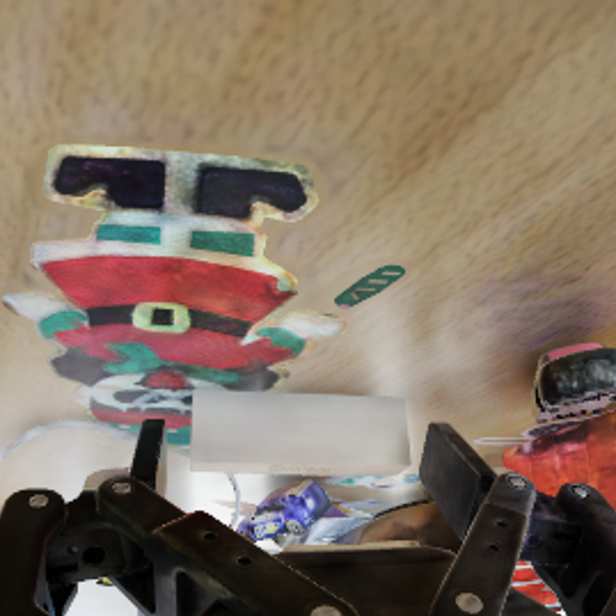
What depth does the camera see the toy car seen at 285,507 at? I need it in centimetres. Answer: Roughly 26 cm.
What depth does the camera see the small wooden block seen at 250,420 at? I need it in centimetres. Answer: Roughly 17 cm.
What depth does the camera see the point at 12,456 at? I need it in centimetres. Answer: Roughly 23 cm.
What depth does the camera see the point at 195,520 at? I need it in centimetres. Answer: Roughly 9 cm.
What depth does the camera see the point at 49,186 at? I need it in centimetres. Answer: Roughly 9 cm.
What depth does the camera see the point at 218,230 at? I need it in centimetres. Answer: Roughly 10 cm.
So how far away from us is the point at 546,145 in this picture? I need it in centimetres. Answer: Roughly 9 cm from the viewpoint.
